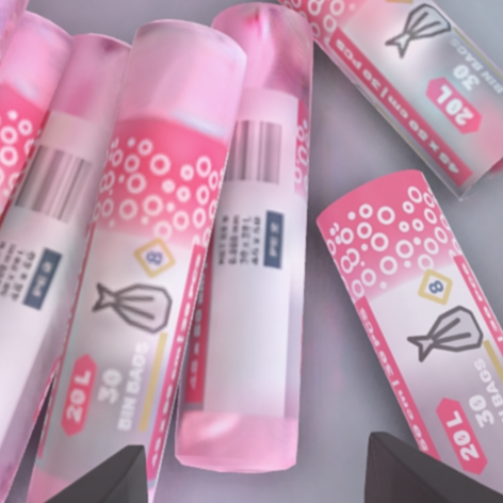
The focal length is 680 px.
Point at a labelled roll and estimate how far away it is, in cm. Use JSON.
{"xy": [248, 232], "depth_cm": 16.2}
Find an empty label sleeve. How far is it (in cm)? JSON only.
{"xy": [402, 51], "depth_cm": 17.3}
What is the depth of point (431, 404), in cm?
15.4
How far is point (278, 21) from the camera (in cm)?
17.8
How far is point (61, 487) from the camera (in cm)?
14.7
